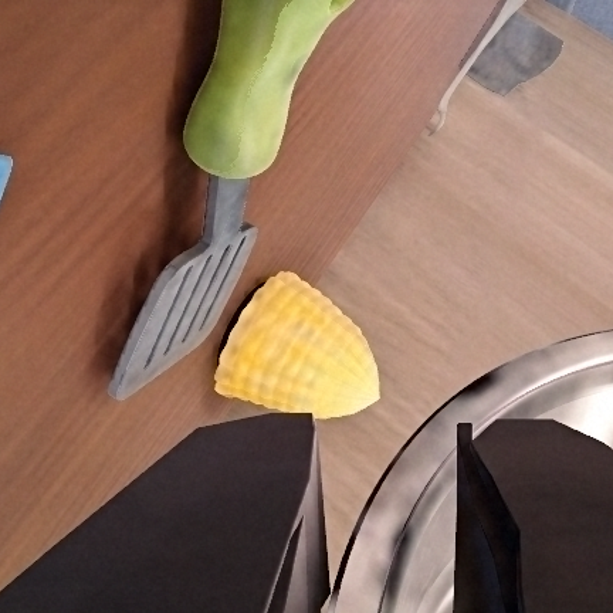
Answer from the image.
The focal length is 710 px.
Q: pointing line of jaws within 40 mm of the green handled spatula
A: No.
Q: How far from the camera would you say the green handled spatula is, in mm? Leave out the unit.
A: 104
